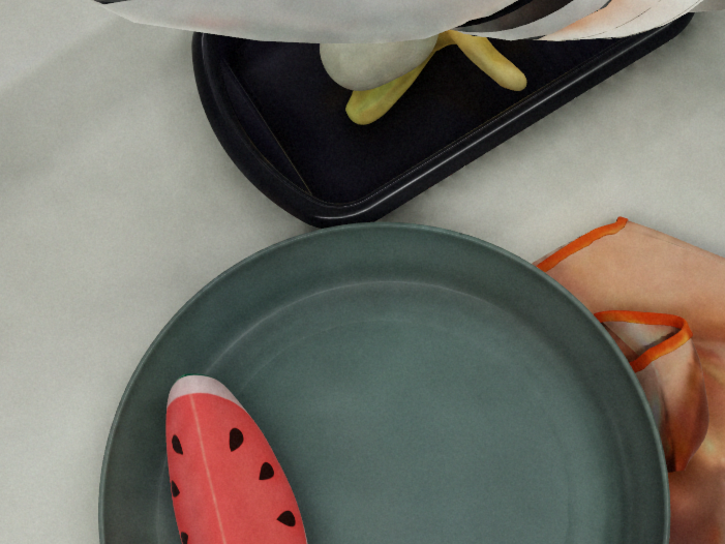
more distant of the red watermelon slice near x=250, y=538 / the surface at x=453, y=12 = red watermelon slice near x=250, y=538
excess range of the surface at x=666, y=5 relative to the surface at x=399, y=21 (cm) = 6.1
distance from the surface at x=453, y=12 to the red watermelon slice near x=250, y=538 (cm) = 30.2
